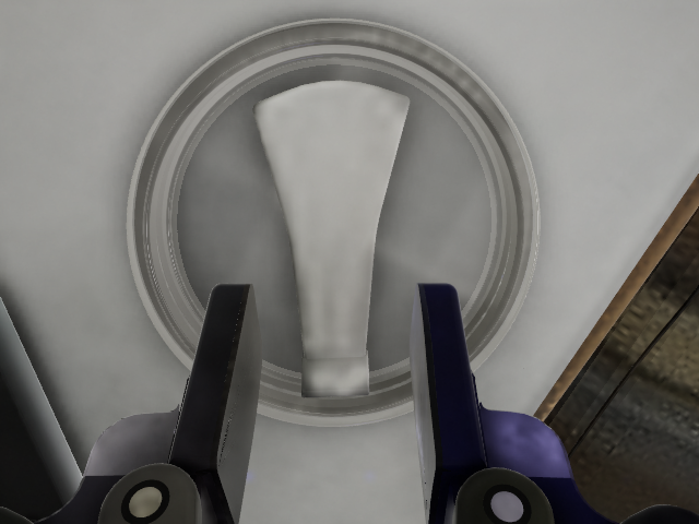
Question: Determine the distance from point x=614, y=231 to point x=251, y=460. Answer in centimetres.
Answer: Approximately 11.2 cm

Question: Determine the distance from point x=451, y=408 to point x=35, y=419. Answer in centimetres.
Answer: Approximately 11.1 cm

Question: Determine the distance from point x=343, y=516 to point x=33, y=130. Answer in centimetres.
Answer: Approximately 12.9 cm

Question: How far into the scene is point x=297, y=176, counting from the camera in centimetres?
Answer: Approximately 13.1 cm

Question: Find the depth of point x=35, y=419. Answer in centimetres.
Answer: Approximately 14.7 cm

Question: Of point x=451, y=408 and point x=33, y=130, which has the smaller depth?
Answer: Point x=451, y=408

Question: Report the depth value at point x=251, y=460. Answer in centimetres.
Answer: Approximately 16.4 cm

